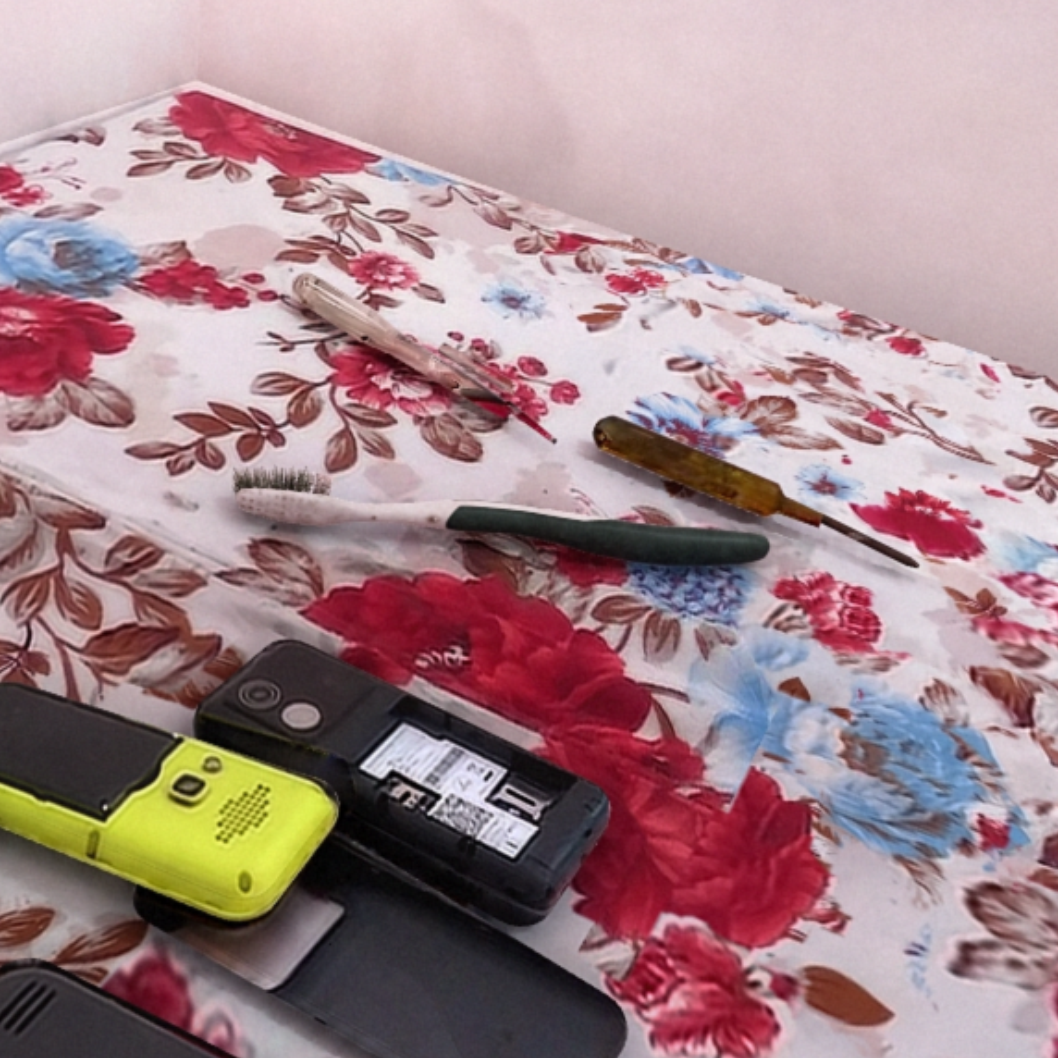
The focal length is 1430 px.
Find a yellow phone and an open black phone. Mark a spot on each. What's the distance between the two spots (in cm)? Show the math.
Yellow phone: at (34, 787), depth: about 34.6 cm
Open black phone: at (415, 777), depth: about 37.7 cm
Difference in the image plane: about 9.0 cm
Depth difference = 37.7 - 34.6 = 3.1 cm
Total distance = sqrt(difference in the image plane^2 + depth difference^2) = sqrt(9.0^2 + 3.1^2) = 9.5 cm
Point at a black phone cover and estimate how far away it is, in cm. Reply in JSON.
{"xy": [474, 1042], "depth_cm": 31.6}
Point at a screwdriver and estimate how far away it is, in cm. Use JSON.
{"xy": [324, 304], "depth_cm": 60.3}
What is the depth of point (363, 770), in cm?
37.6
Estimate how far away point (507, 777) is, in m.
0.382
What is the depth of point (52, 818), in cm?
33.8
